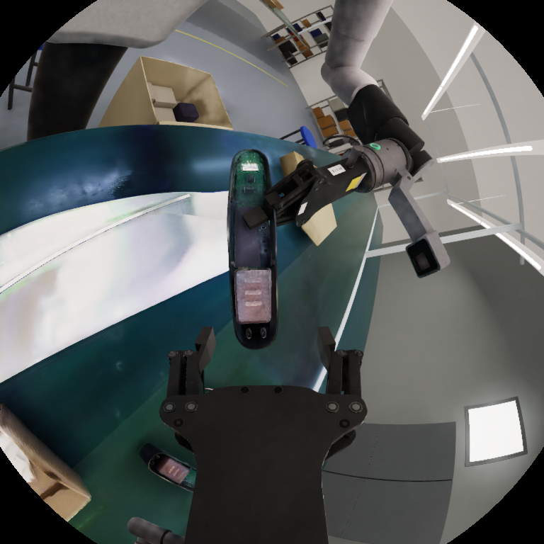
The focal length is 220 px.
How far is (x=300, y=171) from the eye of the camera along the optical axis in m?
0.182

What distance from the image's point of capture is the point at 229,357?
0.396 metres

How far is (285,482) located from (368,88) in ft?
1.610

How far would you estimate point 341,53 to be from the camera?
0.275 metres

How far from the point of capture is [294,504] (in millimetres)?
41

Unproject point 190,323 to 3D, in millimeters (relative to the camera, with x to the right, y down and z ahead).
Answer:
(-132, 83, 336)

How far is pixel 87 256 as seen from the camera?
21.3 cm

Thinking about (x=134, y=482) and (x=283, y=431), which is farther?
(x=134, y=482)

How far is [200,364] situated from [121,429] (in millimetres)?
250

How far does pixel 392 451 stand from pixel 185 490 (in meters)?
1.061

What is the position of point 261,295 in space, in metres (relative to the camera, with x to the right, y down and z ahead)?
(-0.009, 0.019, 0.176)

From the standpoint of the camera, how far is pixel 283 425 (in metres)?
0.073

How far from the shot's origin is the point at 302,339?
0.628 m

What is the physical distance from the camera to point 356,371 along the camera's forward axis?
4.07 inches

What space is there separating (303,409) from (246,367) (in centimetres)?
38.0

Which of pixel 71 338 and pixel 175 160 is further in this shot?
pixel 175 160

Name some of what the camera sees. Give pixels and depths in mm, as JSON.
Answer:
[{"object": "large white sheet", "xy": [118, 280], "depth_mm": 247}, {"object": "long white strip", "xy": [34, 268], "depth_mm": 149}, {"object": "small dark block", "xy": [181, 109], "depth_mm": 759}]

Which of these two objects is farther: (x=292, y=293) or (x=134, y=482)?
(x=292, y=293)
